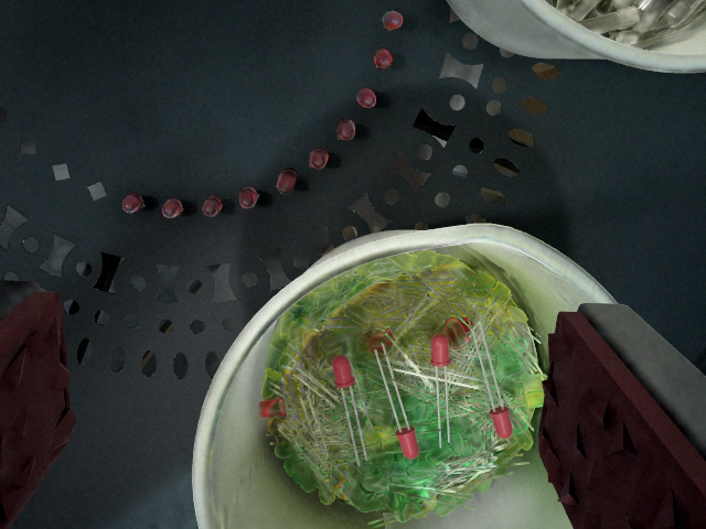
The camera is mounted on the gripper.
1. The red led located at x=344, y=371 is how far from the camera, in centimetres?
Looking through the camera, the red led located at x=344, y=371 is about 20.0 centimetres away.
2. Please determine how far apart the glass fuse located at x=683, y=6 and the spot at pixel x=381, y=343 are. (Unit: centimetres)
Going straight from the glass fuse located at x=683, y=6 to the spot at pixel x=381, y=343 covers 12.1 centimetres.
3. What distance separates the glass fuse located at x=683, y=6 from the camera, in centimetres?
From where the picture was taken, the glass fuse located at x=683, y=6 is about 18.6 centimetres away.
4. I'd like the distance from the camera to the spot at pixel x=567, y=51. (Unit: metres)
In camera coordinates, the spot at pixel x=567, y=51 has a depth of 0.176 metres.
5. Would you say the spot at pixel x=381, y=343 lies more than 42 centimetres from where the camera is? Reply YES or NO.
NO
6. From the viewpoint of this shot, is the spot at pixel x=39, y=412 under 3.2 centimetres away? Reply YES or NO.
NO
